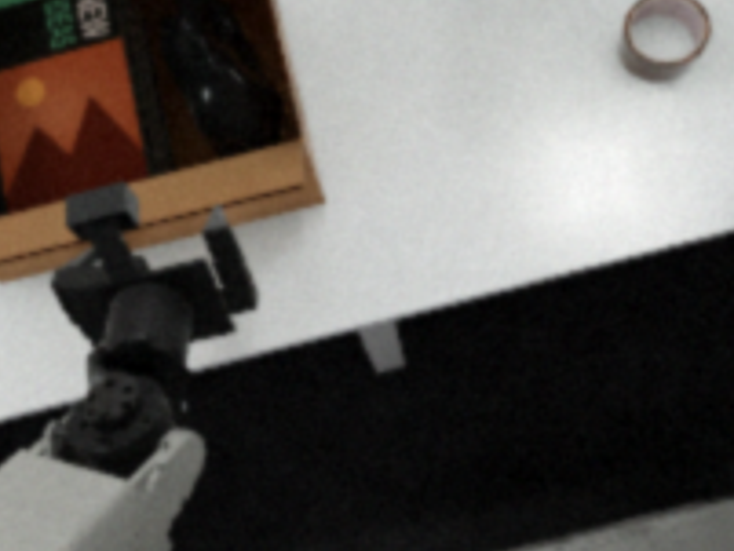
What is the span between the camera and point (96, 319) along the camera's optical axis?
765mm

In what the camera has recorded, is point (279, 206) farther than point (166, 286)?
Yes

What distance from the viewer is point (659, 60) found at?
1243 millimetres

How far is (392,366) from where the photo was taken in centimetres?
195.4

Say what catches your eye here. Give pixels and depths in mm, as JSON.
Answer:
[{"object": "brown tape roll", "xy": [677, 1], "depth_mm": 1263}]

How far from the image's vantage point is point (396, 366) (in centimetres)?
196.5

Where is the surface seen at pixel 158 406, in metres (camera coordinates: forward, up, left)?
(0.649, -0.077, 0.121)

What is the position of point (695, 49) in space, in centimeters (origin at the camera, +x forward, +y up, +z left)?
(124.3, 23.7, -33.6)

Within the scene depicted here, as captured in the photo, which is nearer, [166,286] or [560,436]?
[166,286]

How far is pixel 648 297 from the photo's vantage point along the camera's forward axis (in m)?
1.986

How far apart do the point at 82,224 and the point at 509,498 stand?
1358 mm

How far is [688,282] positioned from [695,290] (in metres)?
0.016

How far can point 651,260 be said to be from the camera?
6.556ft

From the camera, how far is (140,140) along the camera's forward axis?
1.122m

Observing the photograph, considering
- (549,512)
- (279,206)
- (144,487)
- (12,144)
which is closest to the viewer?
(144,487)

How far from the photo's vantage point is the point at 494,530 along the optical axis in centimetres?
192.2

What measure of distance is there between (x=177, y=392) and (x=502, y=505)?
1291mm

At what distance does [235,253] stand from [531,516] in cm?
127.4
